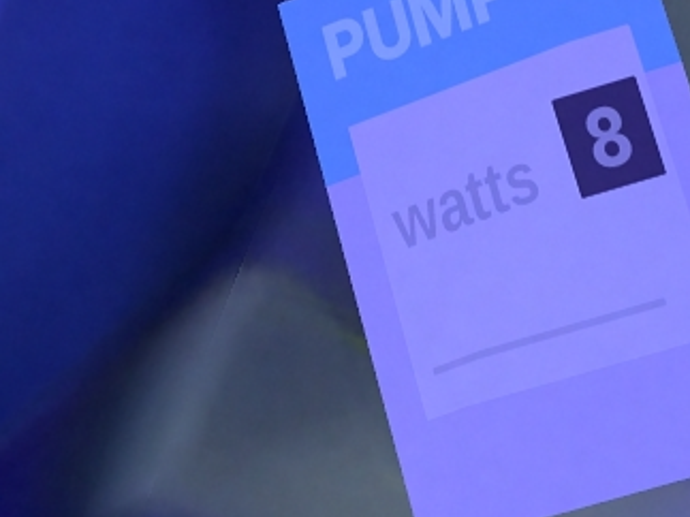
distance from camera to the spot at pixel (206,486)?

37.1 cm.

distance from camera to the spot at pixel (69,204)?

27.0 cm.

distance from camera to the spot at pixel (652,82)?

27.0 cm.

